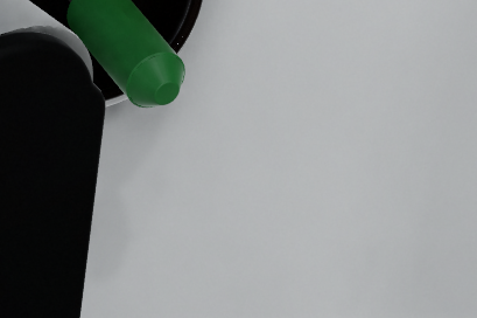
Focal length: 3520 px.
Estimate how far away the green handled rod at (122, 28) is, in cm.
66.0
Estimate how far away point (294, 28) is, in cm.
68.8
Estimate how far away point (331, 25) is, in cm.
68.9
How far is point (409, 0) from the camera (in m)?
0.691
